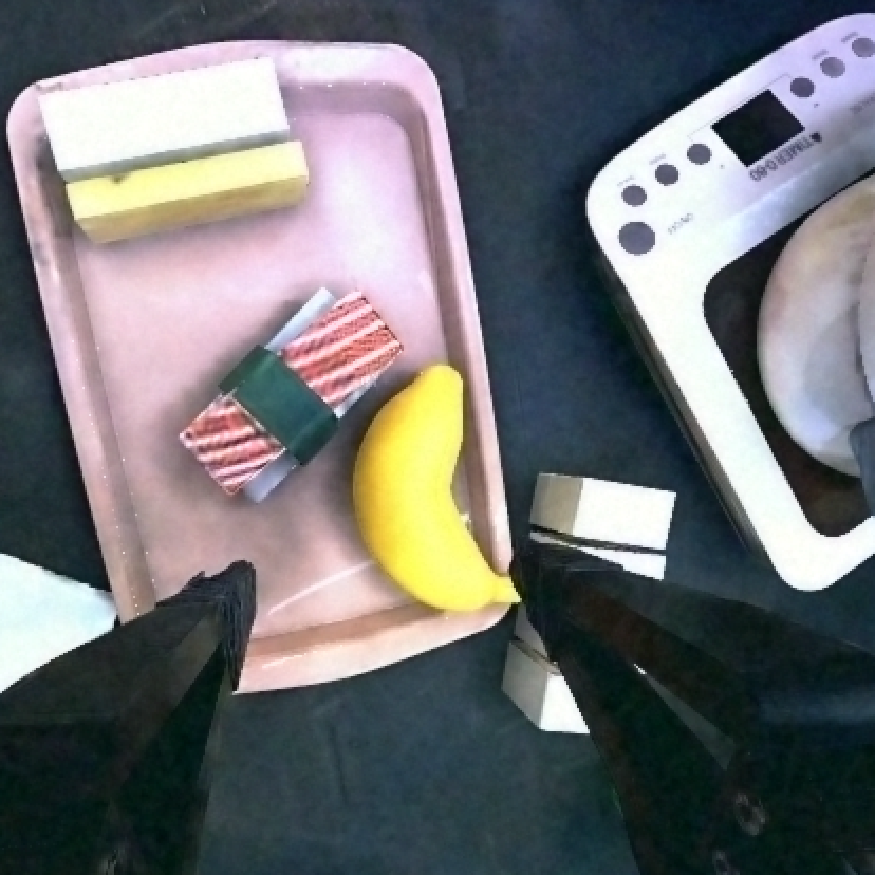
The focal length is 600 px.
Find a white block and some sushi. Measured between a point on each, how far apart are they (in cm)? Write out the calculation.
White block: pixel (647, 523), depth ≈ 21.4 cm
Sushi: pixel (320, 341), depth ≈ 19.3 cm
Difference in the image plane ≈ 13.1 cm
Depth difference = 21.4 - 19.3 = 2.1 cm
Straight-line distance = √(difference in the image plane² + depth difference²) = √(13.1² + 2.1²) = 13.3 cm
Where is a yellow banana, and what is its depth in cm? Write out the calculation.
Position in the image: (421, 474)
Edge pixels: (395, 396), (451, 610)
Size in the image = √((451 - 395)² + (610 - 396)²) = 221 px
Physical size ≈ 8.0 cm
Depth = focal length × physical size / size in the image = 600 × 8.0 / 221 = 21.7 cm
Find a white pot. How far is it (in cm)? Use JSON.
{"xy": [799, 341], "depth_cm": 19.2}
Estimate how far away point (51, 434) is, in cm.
21.8
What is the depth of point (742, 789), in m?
0.075
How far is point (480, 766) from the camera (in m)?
0.255
